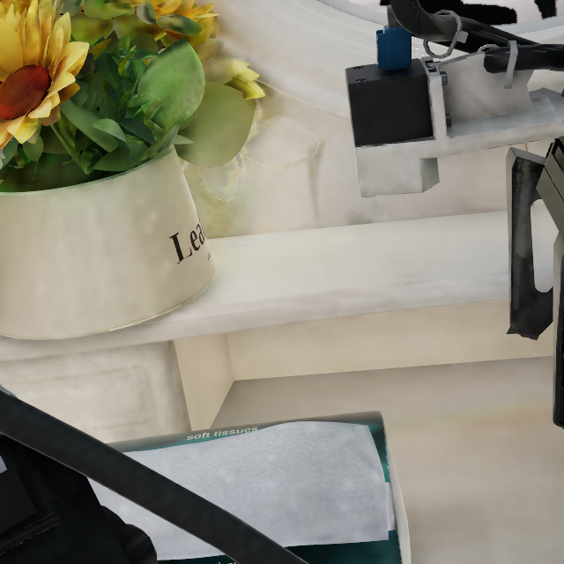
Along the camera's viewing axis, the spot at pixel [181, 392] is 83.3 cm out.
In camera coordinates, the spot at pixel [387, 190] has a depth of 58.0 cm.
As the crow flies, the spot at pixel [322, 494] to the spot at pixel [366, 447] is 3.3 cm.
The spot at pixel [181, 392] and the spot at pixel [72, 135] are 15.3 cm apart.
